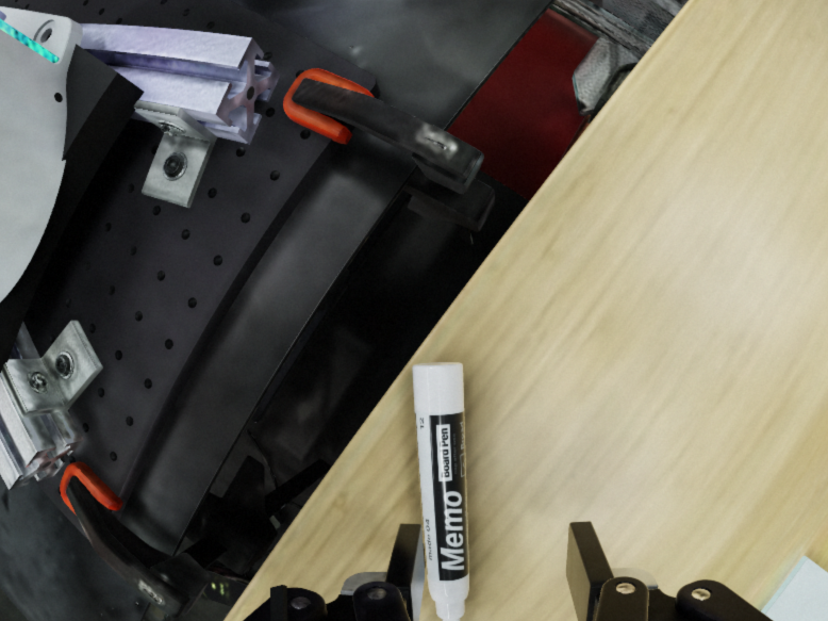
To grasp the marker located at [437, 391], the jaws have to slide left.
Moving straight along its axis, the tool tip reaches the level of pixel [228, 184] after 0.088 metres.
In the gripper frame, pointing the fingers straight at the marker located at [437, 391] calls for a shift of 0.020 metres left and 0.047 metres up.
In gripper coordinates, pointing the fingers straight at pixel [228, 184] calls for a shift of 0.131 metres left and 0.133 metres up.
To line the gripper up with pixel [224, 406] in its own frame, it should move 0.137 metres left and 0.021 metres up.
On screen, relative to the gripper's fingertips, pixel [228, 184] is higher.
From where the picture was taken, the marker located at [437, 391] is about 0.178 metres away.
